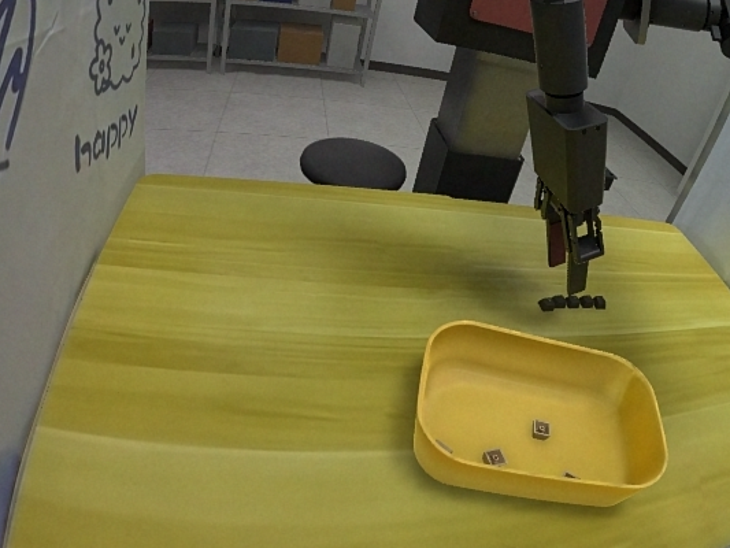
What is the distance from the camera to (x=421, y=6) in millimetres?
752

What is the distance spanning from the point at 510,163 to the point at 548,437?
0.566 m

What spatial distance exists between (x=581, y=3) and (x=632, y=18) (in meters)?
0.561

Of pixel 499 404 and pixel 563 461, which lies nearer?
pixel 563 461

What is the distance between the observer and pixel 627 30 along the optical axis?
2.497 ft

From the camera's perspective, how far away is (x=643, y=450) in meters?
0.394

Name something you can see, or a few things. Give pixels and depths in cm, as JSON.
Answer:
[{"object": "yellow plastic container", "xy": [604, 433], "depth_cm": 44.3}]

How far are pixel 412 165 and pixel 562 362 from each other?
2.086m

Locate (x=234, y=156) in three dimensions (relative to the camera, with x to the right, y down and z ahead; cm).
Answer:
(-63.0, -55.3, 221.2)

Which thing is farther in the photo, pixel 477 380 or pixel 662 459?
pixel 477 380

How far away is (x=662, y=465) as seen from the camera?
13.94 inches

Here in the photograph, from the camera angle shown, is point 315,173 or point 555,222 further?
point 315,173

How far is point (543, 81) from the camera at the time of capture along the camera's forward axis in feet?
1.236

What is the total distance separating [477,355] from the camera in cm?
47.9

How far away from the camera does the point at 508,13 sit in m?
0.648

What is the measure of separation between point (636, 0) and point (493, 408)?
749 mm

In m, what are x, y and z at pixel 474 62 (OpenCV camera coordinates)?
(0.180, -0.354, 0.737)

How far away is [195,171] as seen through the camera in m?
2.057
